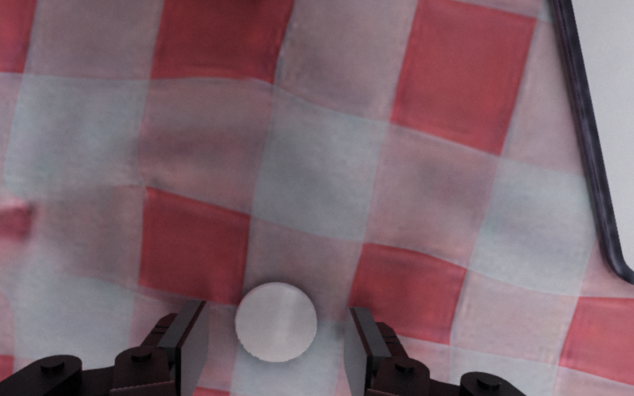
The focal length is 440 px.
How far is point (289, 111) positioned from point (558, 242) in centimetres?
10.9

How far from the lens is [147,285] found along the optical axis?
15.9 centimetres

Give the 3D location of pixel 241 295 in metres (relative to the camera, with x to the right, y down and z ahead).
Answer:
(-0.028, 0.036, 0.161)

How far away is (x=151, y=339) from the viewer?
124mm

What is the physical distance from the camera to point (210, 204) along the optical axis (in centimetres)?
15.6

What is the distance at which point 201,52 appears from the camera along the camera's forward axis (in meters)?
0.149

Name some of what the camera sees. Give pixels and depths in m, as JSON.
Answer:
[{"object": "white round disc", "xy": [289, 332], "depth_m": 0.156}]

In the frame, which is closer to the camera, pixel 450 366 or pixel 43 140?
pixel 43 140

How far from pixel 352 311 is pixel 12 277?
124 millimetres

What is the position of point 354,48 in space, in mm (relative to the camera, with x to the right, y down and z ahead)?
(13, -51, 152)

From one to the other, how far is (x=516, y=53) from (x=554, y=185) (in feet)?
0.159

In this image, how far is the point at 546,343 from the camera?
0.171 m

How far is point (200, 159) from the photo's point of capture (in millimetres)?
153

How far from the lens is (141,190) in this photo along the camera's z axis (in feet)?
0.504

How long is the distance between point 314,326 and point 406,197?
2.24 inches

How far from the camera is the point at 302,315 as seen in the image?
15.7 cm
